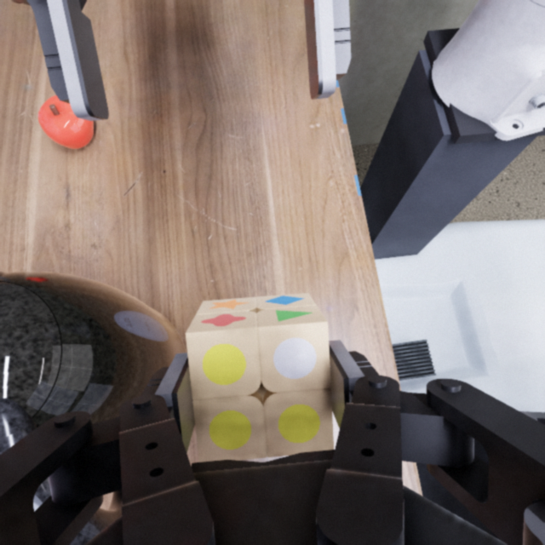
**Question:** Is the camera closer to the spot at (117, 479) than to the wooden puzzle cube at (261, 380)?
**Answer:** yes

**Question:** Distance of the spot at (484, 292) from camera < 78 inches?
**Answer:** yes

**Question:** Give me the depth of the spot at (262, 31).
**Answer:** I'd estimate 21.9 inches.

